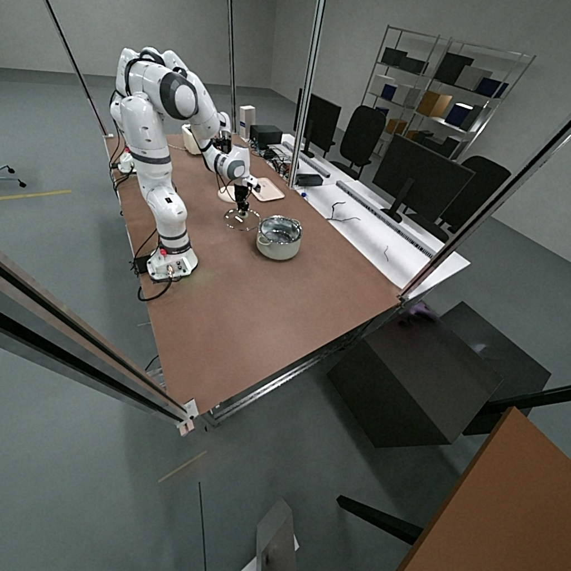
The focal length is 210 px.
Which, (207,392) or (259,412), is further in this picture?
(259,412)

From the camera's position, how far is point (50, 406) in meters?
1.233

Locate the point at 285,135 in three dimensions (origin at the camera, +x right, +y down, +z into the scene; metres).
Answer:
(-0.003, -1.814, 2.576)

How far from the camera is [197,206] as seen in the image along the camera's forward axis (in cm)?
139.8

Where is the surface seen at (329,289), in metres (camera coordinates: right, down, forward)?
(0.232, 0.022, 1.128)

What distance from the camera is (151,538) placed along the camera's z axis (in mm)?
994

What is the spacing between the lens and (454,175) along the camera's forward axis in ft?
4.253

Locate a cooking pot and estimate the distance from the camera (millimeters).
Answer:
[285, 235], 1274 millimeters

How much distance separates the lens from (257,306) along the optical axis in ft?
3.264

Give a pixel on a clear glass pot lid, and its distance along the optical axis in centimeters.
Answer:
(240, 223), 124.9 centimeters

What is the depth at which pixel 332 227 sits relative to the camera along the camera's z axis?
1486 mm

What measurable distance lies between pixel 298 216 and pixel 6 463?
2083 millimetres

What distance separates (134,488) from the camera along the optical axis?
1085mm

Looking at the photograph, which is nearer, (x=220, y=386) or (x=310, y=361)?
(x=220, y=386)

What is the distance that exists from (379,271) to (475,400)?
2.401 feet

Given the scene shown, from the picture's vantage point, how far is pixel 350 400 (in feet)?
4.448

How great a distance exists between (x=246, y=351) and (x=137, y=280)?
5.020 feet

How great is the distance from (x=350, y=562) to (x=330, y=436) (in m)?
0.508

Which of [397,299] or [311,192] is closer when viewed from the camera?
[397,299]
